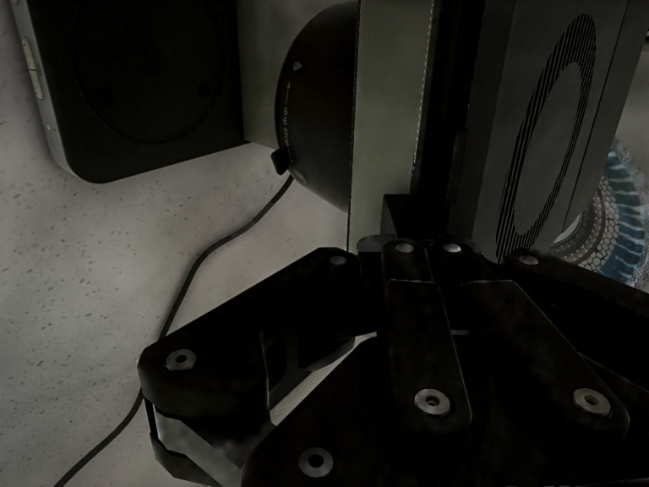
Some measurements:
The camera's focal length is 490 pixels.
At what distance from the camera does pixel column 446, row 380 appear?
a: 8.0cm b: 25.6cm c: 4.5cm d: 14.3cm

a

Of the two, pixel column 99, row 90 and the power cord @ column 184, row 287, which is closest to the camera?
a: pixel column 99, row 90 b: the power cord @ column 184, row 287

a

which one closer to camera, pixel column 343, row 190 or pixel column 245, row 136?
a: pixel column 245, row 136 b: pixel column 343, row 190

b

Find out if pixel column 444, row 459 is farther than 5.6cm from the camera
a: Yes b: No

a

Could you check if pixel column 232, row 308 is closer to the camera than 4.5cm?
a: Yes b: No

b

How long would a straight line from the power cord @ column 184, row 287 to pixel column 99, row 90 be?
a: 23.6cm b: 11.2cm

a

